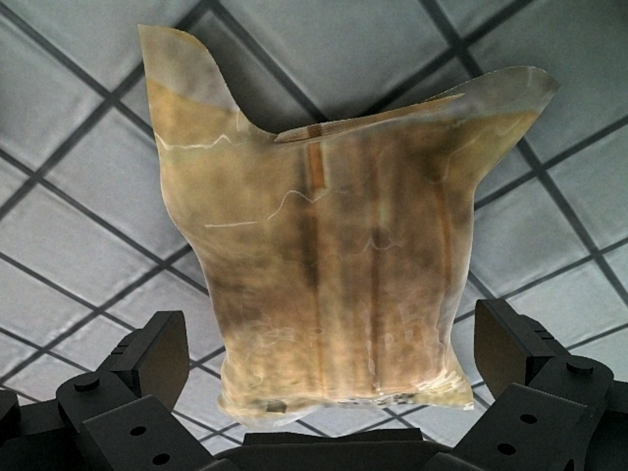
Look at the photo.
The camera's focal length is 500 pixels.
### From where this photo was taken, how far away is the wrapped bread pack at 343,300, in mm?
134 millimeters

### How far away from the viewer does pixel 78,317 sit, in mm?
192 millimeters

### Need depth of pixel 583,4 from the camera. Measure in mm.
117 millimeters

